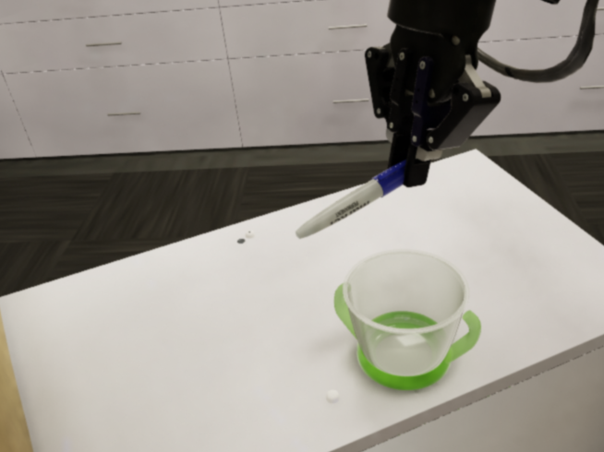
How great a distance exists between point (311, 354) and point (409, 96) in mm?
222

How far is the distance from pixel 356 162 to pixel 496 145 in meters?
0.48

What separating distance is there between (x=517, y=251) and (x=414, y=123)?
184 millimetres

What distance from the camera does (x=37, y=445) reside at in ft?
1.41

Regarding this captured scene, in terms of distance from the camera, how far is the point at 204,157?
214.7cm

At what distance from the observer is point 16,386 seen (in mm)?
460

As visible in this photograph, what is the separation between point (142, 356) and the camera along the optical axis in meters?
0.49

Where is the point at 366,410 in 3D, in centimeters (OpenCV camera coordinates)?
(4.7, 13.5, 42.8)

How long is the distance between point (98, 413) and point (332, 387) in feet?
0.59

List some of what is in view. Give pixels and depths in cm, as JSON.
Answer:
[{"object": "marker", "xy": [313, 224], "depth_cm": 46.5}, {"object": "clear cup", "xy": [383, 287], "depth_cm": 47.4}]

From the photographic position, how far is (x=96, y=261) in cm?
169.2

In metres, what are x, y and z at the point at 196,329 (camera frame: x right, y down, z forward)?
(-0.092, 0.091, 0.512)

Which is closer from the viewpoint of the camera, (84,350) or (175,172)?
(84,350)

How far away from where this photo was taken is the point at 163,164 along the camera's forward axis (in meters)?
2.13

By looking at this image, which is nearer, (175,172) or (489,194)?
(489,194)

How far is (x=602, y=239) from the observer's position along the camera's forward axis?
1.57 metres

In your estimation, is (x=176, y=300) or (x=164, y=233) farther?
(x=164, y=233)

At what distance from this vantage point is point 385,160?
6.608 ft
